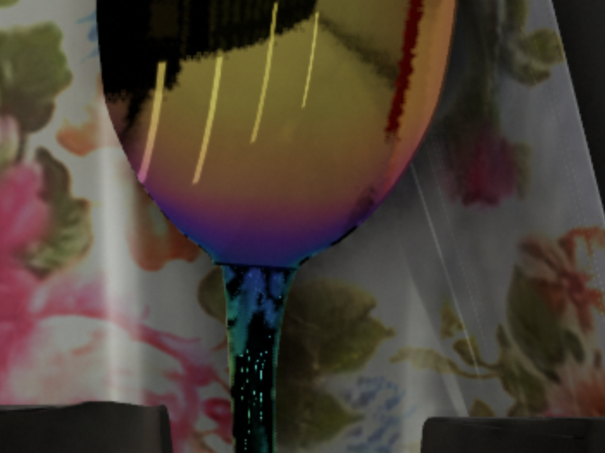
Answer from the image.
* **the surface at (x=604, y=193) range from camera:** 4.6 in
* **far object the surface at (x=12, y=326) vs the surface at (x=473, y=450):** the surface at (x=12, y=326)
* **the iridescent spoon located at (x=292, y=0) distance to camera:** 4.1 in
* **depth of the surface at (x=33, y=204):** 4.4 in
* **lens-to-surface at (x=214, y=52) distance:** 4.2 in
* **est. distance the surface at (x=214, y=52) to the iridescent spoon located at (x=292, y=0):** 0.4 in
